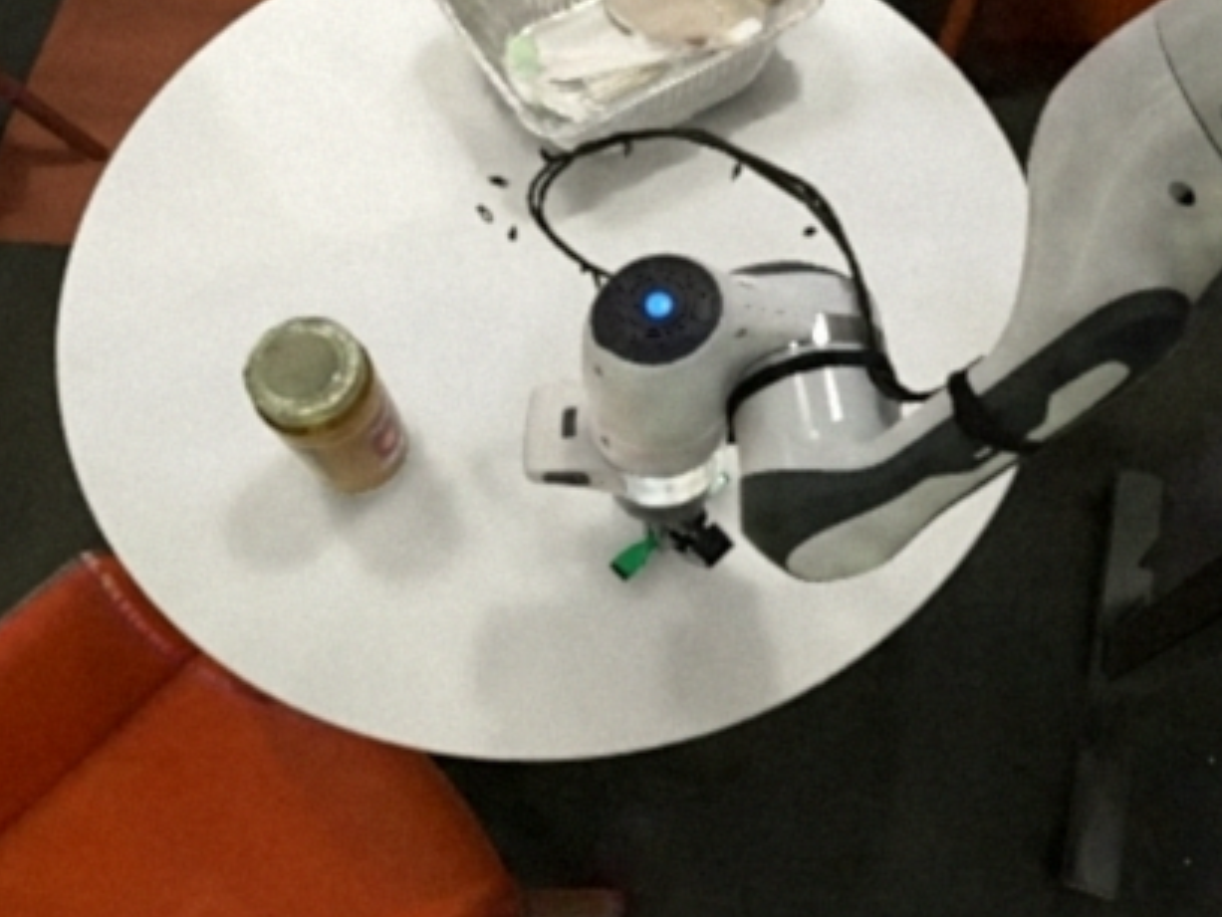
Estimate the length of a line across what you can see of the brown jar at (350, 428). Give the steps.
Real size ≈ 8.6 cm
Edges: (296, 459), (396, 403)
Size in pixels = √((396 − 296)² + (459 − 403)²) = 115 px
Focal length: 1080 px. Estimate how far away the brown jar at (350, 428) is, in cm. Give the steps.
Depth = focal length × real size / size in pixels = 1080 × 8.6 / 115 = 80.8 cm
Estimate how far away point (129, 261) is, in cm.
99.6
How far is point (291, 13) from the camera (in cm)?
113.8
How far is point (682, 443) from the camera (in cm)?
61.8
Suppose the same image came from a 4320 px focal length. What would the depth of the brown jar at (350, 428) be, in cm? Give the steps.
Depth = focal length × real size / size in pixels = 4320 × 8.6 / 115 = 323.1 cm
